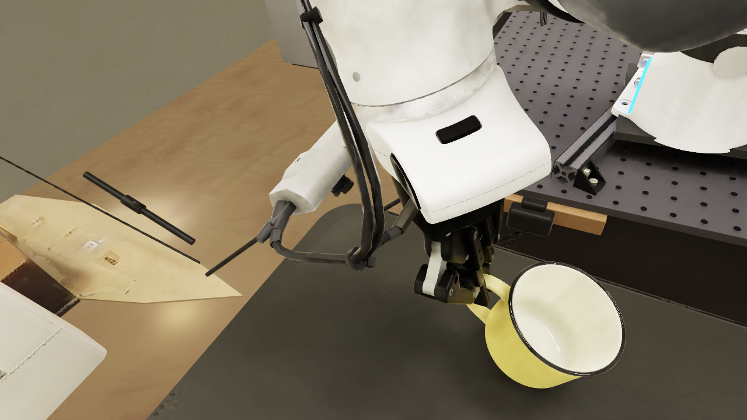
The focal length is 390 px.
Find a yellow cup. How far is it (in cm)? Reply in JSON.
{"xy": [532, 331], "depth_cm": 39.5}
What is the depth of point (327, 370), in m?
0.432
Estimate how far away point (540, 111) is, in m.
0.650
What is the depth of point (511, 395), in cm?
38.8
